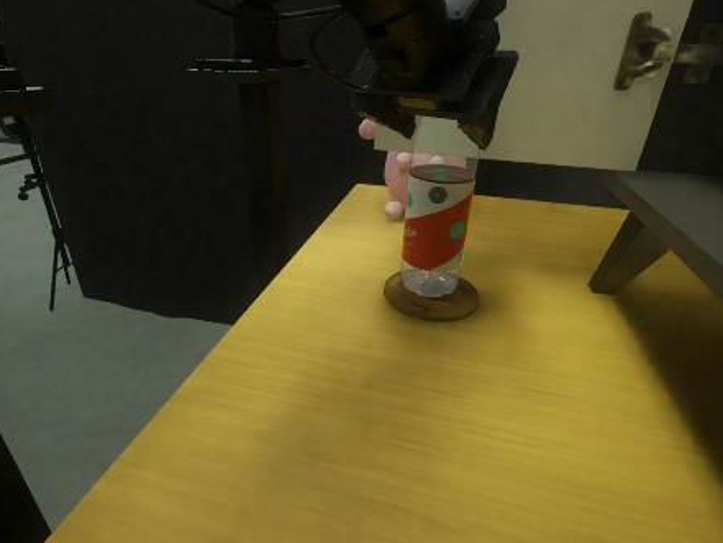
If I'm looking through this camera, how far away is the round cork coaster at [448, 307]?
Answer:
0.420 m
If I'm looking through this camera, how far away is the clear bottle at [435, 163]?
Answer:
0.363 m
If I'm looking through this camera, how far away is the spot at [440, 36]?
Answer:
0.266 m
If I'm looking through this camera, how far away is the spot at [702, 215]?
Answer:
0.308 m
